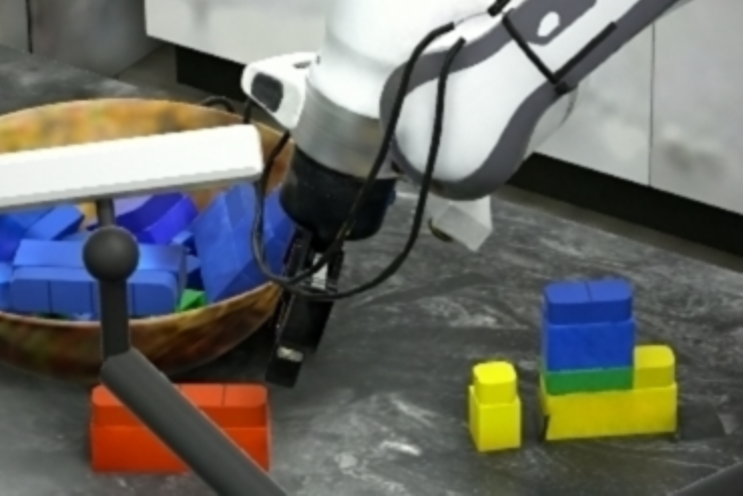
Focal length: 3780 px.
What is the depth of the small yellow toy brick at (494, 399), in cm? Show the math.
True span ≈ 6.3 cm
Opposite edges: (494, 361), (494, 449)
Span in pixels = 449 - 361 = 88 px
Depth = focal length · true span / span in pixels = 3780 · 6.3 / 88 = 270.6 cm
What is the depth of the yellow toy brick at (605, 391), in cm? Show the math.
True span ≈ 9.7 cm
Opposite edges: (540, 396), (676, 387)
Span in pixels = √((676 - 540)² + (396 - 387)²) = 136 px
Depth = focal length · true span / span in pixels = 3780 · 9.7 / 136 = 269.6 cm
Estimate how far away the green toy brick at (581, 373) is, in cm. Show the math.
True span ≈ 6.6 cm
Opposite edges: (540, 373), (634, 373)
Span in pixels = 634 - 540 = 94 px
Depth = focal length · true span / span in pixels = 3780 · 6.6 / 94 = 265.4 cm
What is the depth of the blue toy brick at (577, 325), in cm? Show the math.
True span ≈ 6.5 cm
Opposite edges: (542, 328), (634, 322)
Span in pixels = √((634 - 542)² + (328 - 322)²) = 92 px
Depth = focal length · true span / span in pixels = 3780 · 6.5 / 92 = 267.1 cm
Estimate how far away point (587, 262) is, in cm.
294.0
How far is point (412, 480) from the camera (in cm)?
268.1
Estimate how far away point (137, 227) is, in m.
2.903
